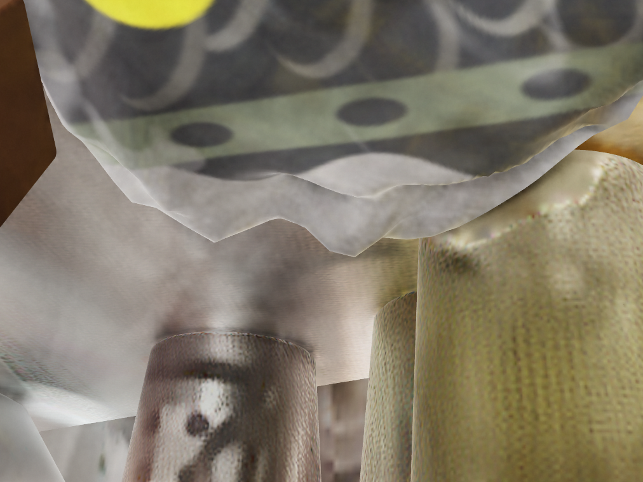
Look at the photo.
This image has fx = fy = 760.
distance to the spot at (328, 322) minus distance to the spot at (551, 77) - 18 cm
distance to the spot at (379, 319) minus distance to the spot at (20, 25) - 17 cm
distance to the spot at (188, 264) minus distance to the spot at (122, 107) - 12 cm
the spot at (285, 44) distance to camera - 10 cm
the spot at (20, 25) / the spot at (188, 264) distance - 15 cm
